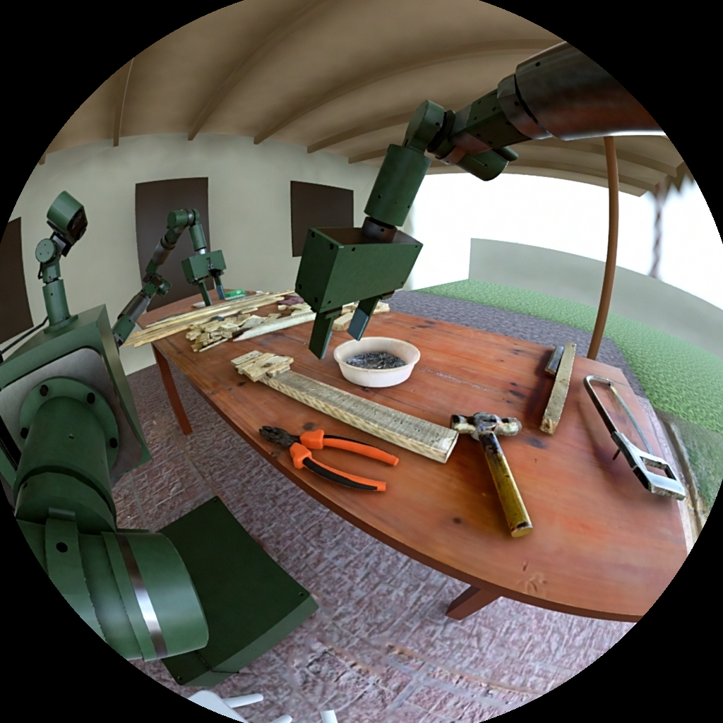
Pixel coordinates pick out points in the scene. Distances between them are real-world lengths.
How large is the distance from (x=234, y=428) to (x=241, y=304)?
33.12 inches

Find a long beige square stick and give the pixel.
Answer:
(550, 421)

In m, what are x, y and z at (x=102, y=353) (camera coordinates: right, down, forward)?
(-0.295, -0.009, 0.194)

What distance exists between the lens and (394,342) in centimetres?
59.5

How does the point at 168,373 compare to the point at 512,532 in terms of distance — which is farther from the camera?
the point at 168,373

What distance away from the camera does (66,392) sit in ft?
0.45

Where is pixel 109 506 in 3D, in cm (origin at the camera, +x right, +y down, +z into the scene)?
(-19.4, 11.1, 11.1)

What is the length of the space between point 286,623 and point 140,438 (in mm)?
651

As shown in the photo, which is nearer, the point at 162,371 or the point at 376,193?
the point at 376,193

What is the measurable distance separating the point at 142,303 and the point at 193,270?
25.2 cm

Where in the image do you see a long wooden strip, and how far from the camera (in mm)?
(389,421), 362 mm

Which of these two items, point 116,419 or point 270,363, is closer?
point 116,419

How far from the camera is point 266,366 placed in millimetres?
504

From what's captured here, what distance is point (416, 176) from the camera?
0.20m

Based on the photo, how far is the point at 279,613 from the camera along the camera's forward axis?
1.428ft

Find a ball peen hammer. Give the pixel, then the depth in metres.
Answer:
(513,505), 0.214 metres

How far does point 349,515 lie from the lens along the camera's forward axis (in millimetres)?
254

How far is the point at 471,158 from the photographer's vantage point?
0.18 meters

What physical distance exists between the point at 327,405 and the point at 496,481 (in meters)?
0.27

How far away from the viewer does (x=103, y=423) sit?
17.5 centimetres

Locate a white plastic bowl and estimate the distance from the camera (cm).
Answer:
[398,349], 59.0 cm

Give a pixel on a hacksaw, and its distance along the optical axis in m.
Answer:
(633, 454), 0.213 m
